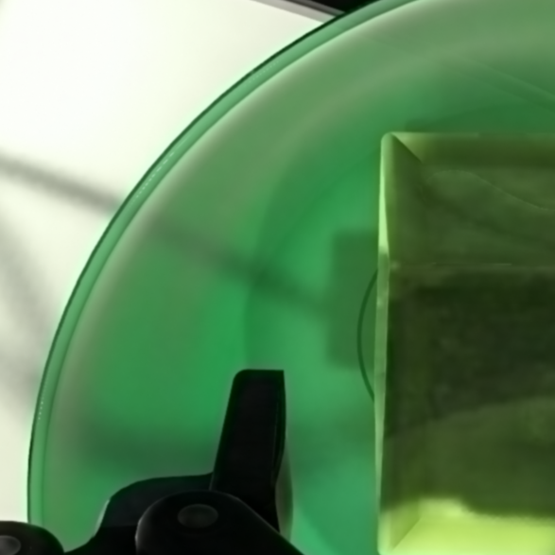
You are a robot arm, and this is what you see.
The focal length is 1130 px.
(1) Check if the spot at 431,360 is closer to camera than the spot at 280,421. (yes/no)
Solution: No.
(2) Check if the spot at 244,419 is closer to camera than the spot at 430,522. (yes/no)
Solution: Yes.
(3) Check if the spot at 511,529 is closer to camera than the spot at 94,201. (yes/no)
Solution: Yes.
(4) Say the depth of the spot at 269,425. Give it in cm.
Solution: 13.8 centimetres or so.
